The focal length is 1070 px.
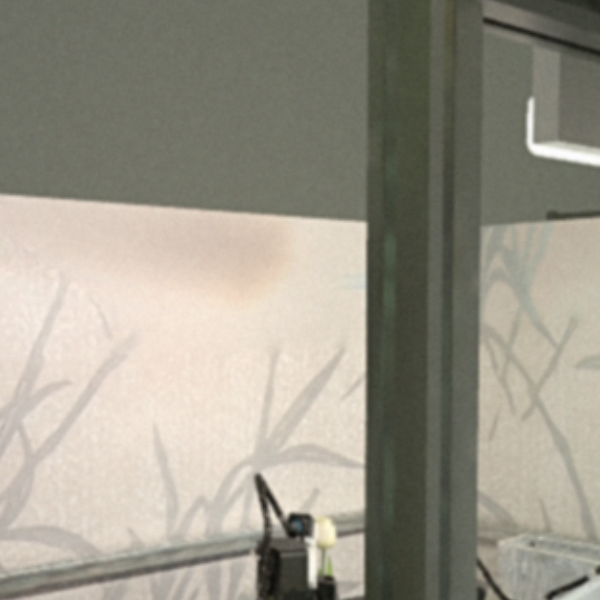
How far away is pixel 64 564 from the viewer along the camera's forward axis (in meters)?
1.56

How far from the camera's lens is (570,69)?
0.64 m

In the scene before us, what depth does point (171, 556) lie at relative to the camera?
170.3cm

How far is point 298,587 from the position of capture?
123.0 cm
